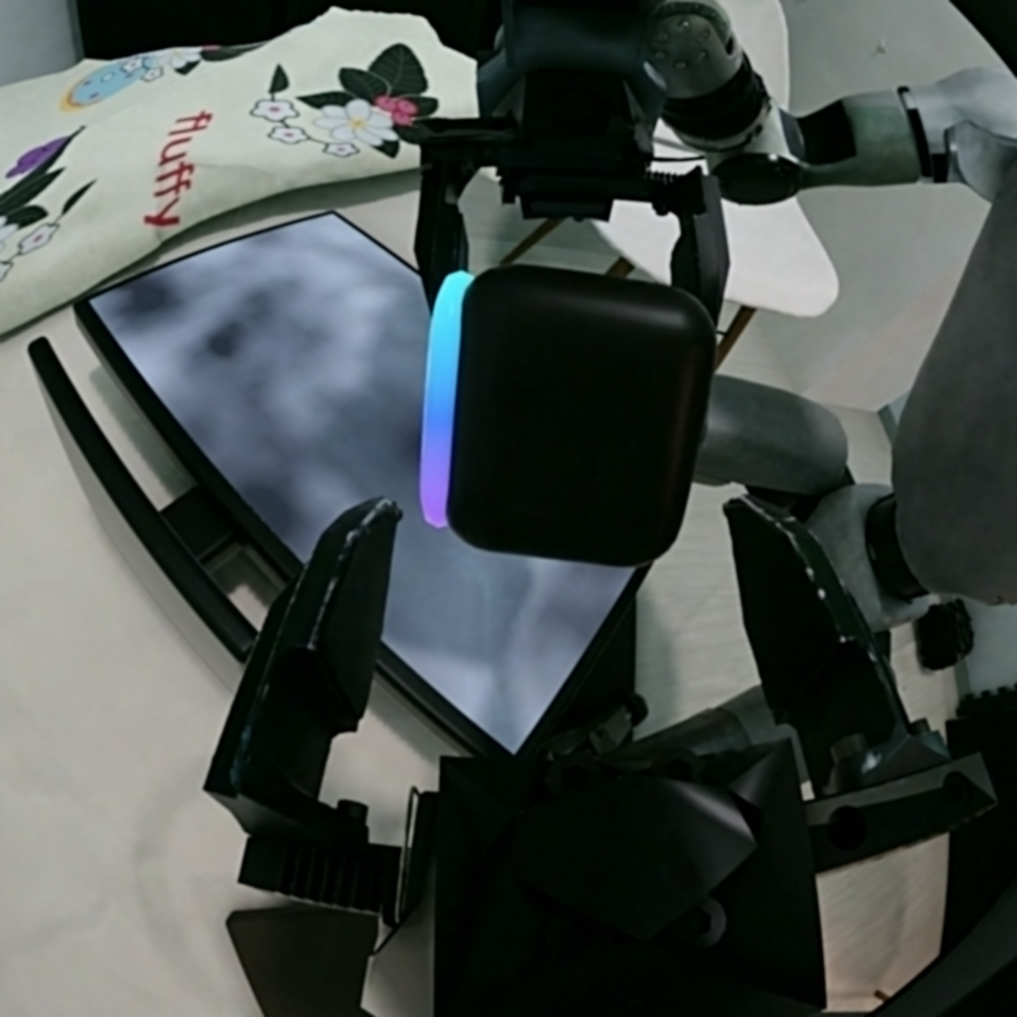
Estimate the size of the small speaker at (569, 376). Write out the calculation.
Actual size ≈ 7.4 cm
Edges: (547, 559), (582, 271)
Apparent size = √((582 − 547)² + (559 − 271)²) = 290 px
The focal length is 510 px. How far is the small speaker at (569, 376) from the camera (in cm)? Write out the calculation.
Distance from the camera = focal length × actual size / apparent size = 510 × 7.4 / 290 = 13.0 cm
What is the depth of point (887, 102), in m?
0.18
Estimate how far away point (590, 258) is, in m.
1.17
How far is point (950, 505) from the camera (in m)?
0.24
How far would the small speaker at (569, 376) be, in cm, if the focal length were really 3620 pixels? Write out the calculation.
Distance from the camera = focal length × actual size / apparent size = 3620 × 7.4 / 290 = 92.4 cm
